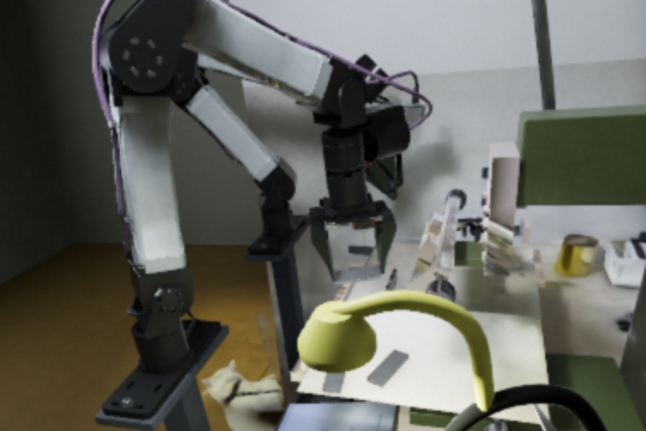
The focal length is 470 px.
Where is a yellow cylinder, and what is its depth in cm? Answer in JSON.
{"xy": [569, 262], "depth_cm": 100.4}
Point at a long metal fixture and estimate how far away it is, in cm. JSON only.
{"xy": [433, 272], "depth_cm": 53.5}
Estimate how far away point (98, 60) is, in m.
0.490
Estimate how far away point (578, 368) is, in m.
0.724
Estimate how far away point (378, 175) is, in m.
0.890
